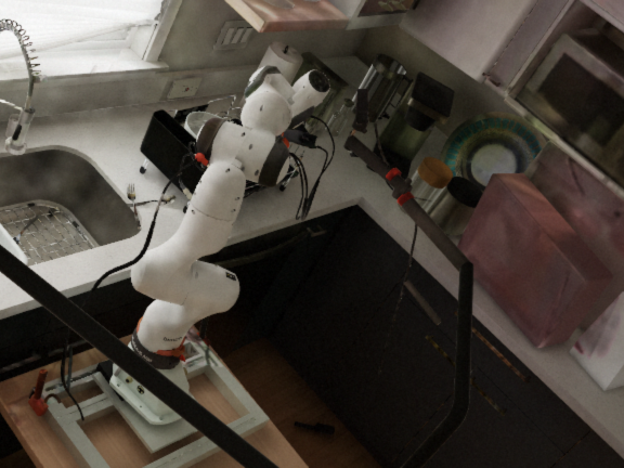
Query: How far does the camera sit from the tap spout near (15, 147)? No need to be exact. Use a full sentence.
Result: The tap spout near (15, 147) has a depth from the camera of 7 ft.
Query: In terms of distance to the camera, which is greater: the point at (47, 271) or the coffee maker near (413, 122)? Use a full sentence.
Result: For the point at (47, 271) versus the coffee maker near (413, 122), the deeper object is the coffee maker near (413, 122).
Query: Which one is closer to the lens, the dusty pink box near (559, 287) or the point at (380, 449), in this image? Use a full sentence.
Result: Of the dusty pink box near (559, 287) and the point at (380, 449), the shallower in depth is the dusty pink box near (559, 287).
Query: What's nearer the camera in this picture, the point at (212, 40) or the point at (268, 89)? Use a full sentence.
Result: Of the point at (212, 40) and the point at (268, 89), the lower depth value goes to the point at (268, 89).
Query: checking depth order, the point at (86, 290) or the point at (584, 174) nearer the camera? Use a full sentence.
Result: Of the point at (86, 290) and the point at (584, 174), the lower depth value goes to the point at (86, 290).
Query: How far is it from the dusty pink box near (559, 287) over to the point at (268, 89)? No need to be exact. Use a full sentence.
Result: Going straight from the dusty pink box near (559, 287) to the point at (268, 89) covers 4 ft.
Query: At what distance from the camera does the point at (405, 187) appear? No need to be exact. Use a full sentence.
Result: The estimated depth of the point at (405, 187) from the camera is 7 ft.
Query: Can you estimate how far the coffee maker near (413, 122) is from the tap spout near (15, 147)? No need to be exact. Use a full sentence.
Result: The distance of the tap spout near (15, 147) from the coffee maker near (413, 122) is about 5 ft.
